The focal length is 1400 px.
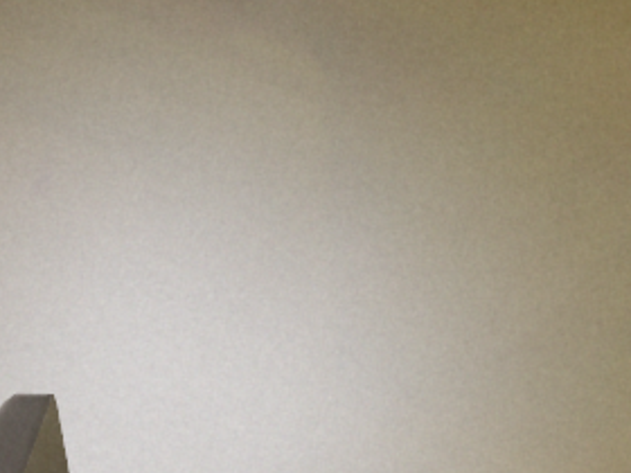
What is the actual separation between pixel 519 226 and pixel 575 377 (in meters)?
0.03

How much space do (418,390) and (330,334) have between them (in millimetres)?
21

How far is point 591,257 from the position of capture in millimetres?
297

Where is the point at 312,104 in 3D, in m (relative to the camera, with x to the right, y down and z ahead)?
(-0.001, -0.028, 0.299)

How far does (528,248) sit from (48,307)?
100 mm

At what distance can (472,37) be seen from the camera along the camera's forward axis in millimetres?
307

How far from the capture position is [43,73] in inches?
11.56

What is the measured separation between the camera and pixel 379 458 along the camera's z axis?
0.28 meters

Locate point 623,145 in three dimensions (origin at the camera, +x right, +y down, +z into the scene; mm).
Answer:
(67, -20, 305)

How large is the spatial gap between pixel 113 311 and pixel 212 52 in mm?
60

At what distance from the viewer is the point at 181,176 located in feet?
0.95

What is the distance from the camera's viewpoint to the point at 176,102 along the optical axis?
0.29 m

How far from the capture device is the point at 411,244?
29.3 centimetres

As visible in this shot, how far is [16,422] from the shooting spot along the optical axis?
9.3 centimetres

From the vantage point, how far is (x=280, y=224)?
29.1cm

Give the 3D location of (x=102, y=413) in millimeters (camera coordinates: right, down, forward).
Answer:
(-42, 34, 277)
